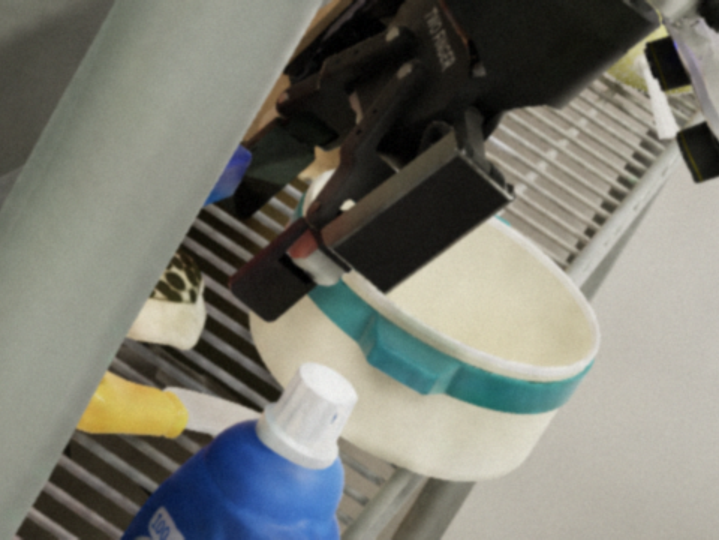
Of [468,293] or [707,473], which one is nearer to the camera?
[468,293]

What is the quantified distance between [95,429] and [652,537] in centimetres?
92.2

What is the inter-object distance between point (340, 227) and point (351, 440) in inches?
4.70

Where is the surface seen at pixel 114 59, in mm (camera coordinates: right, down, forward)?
(-33, -29, 455)

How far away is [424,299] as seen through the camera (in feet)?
4.343

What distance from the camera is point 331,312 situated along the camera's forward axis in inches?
47.65

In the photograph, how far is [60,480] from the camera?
5.999 feet

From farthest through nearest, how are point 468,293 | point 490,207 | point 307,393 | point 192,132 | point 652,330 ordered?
point 652,330 > point 468,293 > point 490,207 > point 307,393 > point 192,132

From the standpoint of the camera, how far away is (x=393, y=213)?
1123 millimetres

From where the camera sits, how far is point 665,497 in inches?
78.61

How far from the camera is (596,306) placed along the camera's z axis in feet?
6.465

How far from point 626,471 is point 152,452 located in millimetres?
876

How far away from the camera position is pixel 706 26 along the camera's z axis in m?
1.179

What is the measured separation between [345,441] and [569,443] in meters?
0.141

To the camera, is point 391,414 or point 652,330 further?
point 652,330

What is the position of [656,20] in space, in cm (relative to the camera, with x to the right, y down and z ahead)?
(10.3, -8.6, 115.6)

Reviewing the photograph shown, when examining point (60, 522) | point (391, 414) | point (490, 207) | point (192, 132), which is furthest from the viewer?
point (60, 522)

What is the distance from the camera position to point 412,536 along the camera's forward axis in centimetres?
195.9

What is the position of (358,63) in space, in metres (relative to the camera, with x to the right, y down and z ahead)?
(0.000, -0.073, 1.185)

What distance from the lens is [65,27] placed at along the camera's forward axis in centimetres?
68.2

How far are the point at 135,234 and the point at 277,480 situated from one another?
1.654 feet

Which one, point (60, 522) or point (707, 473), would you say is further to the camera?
point (707, 473)

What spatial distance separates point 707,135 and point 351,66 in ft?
0.425
